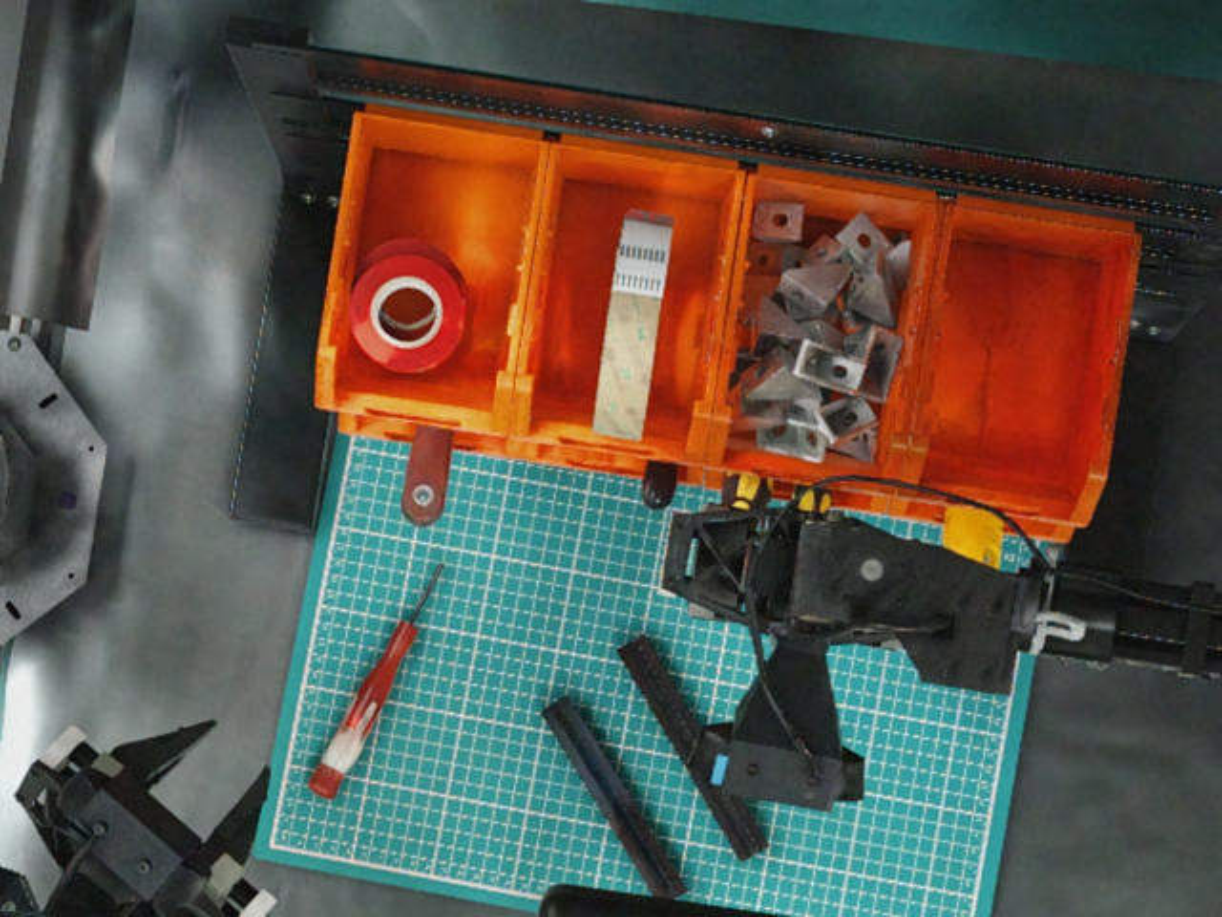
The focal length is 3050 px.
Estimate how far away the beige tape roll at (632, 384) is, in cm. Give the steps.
Real span ≈ 11.9 cm
Opposite edges: (615, 437), (649, 212)
Apparent span = √((649 − 615)² + (437 − 212)²) = 228 px
Depth = focal length × real span ÷ apparent span = 3050 × 11.9 ÷ 228 = 159.2 cm
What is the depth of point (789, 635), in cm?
154.7
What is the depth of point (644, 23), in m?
1.925
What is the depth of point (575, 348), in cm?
167.6
